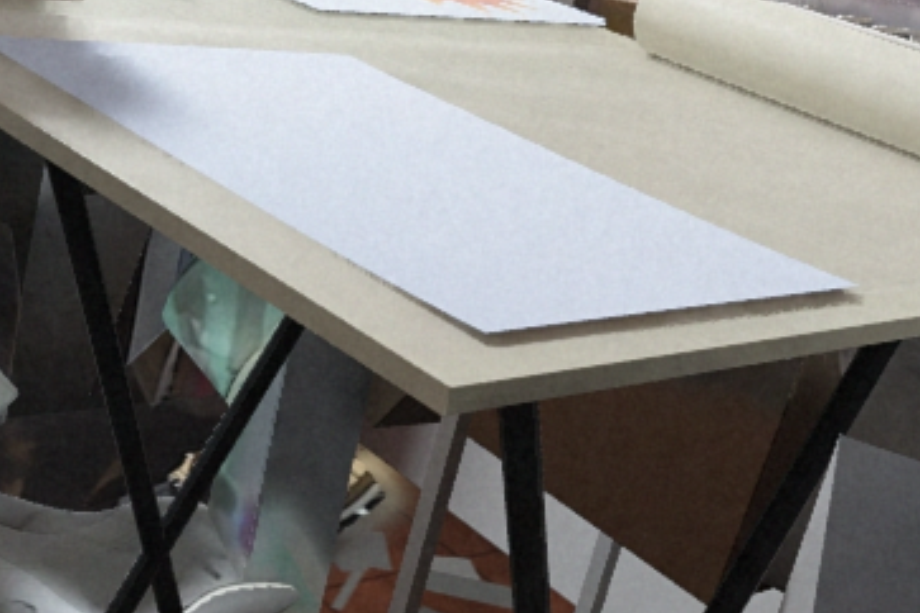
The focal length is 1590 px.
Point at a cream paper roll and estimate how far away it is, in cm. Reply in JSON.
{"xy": [824, 79], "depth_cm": 96.5}
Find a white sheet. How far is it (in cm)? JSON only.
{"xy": [477, 234], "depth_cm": 56.4}
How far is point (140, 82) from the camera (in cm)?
65.9
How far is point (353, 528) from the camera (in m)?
2.083
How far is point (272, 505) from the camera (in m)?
1.596
